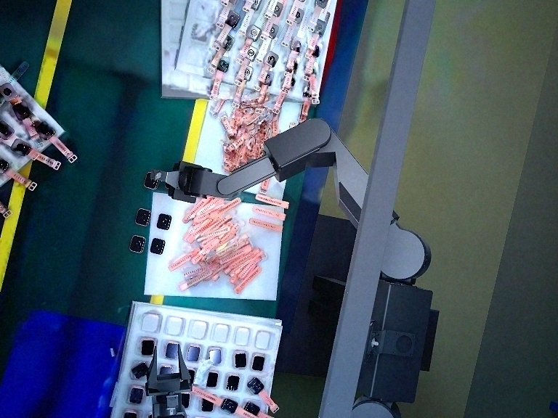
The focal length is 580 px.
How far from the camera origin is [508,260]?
8.740 ft

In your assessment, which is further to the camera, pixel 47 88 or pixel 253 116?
pixel 253 116

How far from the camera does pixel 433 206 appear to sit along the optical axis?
2565mm

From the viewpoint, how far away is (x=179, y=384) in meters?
1.294

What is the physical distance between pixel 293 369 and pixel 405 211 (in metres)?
0.863

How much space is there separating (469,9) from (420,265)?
1764 mm

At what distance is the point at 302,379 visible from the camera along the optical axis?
240.7 cm

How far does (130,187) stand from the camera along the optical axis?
1.577m

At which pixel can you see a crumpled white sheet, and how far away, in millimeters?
(200,376), 1578 millimeters

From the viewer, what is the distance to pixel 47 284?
1522 mm

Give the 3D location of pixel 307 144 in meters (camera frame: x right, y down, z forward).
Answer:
(0.071, -0.160, 1.413)

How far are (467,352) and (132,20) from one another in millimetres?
2000

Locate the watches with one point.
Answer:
(19, 105)

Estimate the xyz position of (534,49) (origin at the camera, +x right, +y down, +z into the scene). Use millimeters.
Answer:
(1200, -749, 2702)

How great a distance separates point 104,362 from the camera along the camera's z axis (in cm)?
155.8

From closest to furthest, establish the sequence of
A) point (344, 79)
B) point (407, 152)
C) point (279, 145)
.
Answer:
point (279, 145) < point (344, 79) < point (407, 152)

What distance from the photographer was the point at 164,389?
4.217 feet

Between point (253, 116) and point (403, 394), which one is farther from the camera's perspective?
point (253, 116)

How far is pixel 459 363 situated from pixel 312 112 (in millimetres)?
1505

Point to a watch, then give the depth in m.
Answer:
(229, 404), 1.595 m
